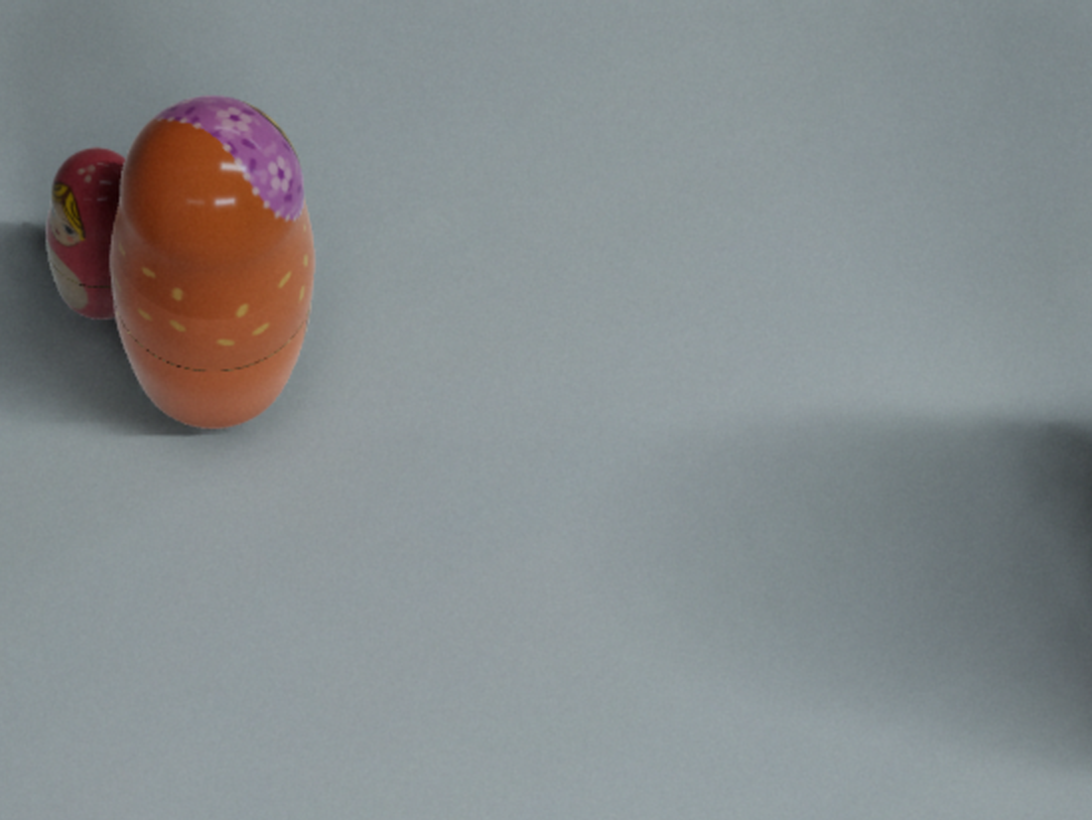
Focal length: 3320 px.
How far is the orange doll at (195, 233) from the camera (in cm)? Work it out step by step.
Actual span: about 4.0 cm
Opposite edges: (113, 233), (311, 233)
Span in pixels = 311 - 113 = 198 px
Distance = focal length * actual span / span in pixels = 3320 * 4.0 / 198 = 67.1 cm
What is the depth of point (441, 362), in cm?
72.5
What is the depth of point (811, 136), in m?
0.758
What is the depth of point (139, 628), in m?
0.691
